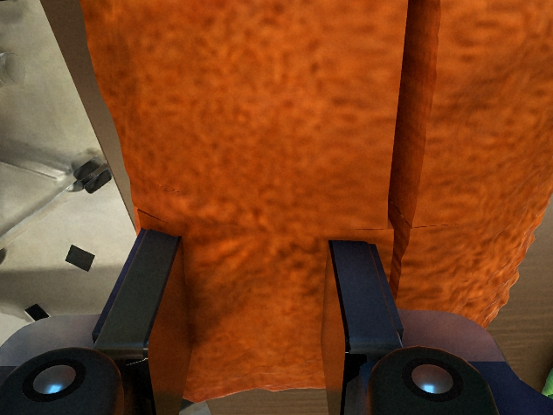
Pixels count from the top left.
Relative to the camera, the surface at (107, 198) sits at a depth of 108 centimetres.
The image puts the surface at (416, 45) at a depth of 7 centimetres.
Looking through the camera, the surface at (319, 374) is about 10 centimetres away.
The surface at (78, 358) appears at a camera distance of 5 centimetres.
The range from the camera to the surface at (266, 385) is 10 centimetres.
